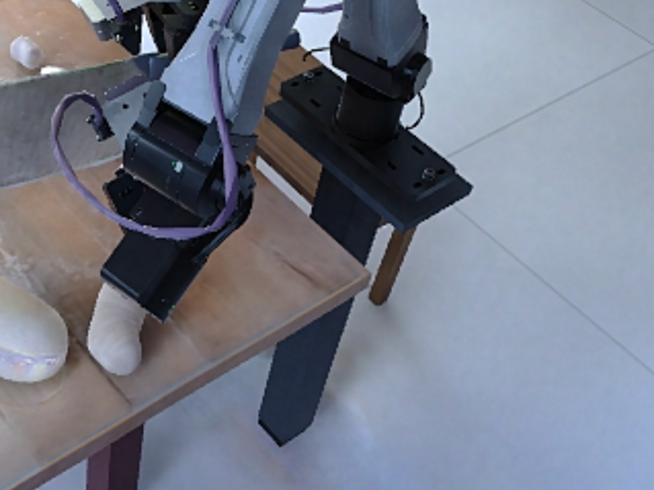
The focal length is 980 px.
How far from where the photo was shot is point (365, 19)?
2.702ft

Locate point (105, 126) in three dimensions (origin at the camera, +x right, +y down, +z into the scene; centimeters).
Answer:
(-18.4, -9.9, 79.5)

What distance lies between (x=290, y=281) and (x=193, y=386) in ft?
0.470

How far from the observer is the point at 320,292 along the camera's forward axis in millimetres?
910

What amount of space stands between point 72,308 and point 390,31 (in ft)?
1.194

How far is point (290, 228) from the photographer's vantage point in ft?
3.140

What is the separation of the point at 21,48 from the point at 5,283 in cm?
33.9

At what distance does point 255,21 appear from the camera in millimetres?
619

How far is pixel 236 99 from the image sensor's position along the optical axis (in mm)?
629

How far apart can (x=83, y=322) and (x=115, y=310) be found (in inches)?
1.91

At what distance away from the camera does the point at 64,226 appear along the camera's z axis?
35.55 inches

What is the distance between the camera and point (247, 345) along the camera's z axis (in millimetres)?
853

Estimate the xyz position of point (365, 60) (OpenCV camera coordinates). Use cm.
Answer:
(3.4, -16.5, 87.9)

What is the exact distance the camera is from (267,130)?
4.612 feet

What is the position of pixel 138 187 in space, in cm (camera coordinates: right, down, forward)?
(-15.6, -4.7, 79.6)

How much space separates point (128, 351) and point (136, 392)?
3.6 cm

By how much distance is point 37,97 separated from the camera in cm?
82.2

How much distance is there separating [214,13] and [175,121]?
0.253 feet
